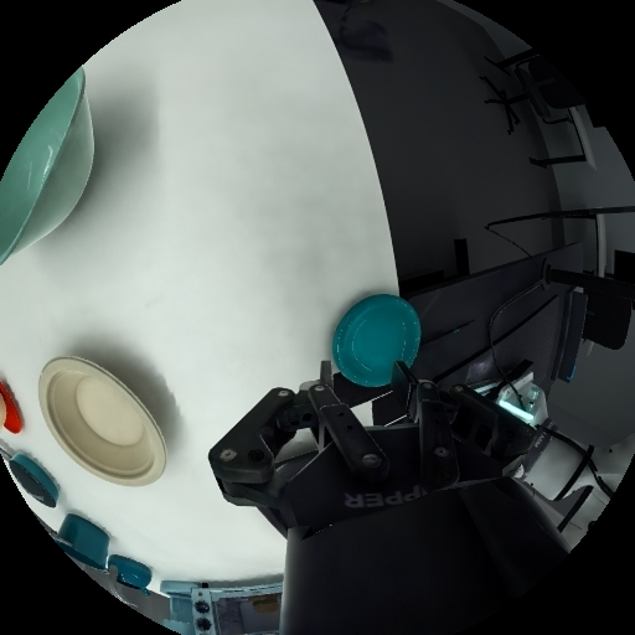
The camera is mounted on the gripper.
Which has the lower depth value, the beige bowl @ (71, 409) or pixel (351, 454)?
pixel (351, 454)

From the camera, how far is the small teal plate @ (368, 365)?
23.8 cm

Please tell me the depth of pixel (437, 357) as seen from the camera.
33.2 cm

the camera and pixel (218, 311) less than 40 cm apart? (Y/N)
Y

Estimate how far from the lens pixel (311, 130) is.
16.9 cm

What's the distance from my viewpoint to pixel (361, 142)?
18.4 cm

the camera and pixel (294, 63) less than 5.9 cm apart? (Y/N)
N

